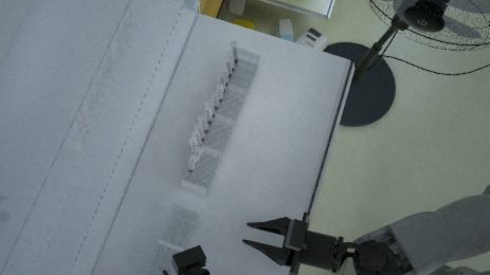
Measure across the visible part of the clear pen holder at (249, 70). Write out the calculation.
True span: about 30.7 cm
Edges: (192, 190), (249, 51)
Span in the image = sqrt((249 - 192)^2 + (190 - 51)^2) = 150 px
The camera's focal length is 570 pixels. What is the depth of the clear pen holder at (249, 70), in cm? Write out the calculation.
Depth = focal length * true span / span in the image = 570 * 30.7 / 150 = 116.7 cm
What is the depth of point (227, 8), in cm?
257.8
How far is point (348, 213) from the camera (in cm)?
229.2
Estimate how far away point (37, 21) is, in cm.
47.2
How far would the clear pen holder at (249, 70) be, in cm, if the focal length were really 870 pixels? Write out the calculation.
Depth = focal length * true span / span in the image = 870 * 30.7 / 150 = 178.1 cm
